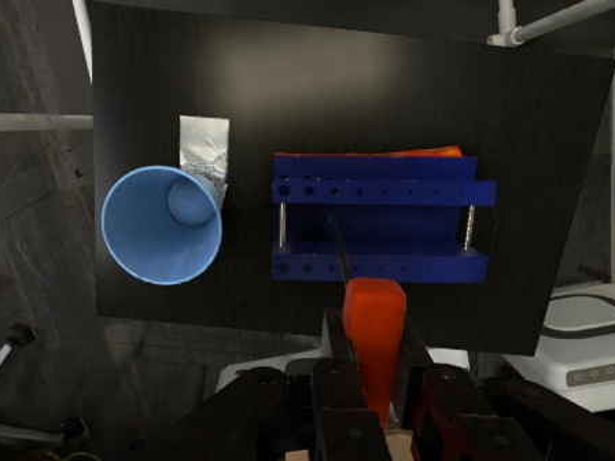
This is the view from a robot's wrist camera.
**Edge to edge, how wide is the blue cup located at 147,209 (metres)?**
I'd put it at 0.091m.

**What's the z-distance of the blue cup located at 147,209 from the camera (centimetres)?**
Its depth is about 41.2cm.

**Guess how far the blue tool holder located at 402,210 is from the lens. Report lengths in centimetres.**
It's 46.0cm away.

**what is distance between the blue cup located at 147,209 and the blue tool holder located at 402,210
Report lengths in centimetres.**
approx 25.3cm

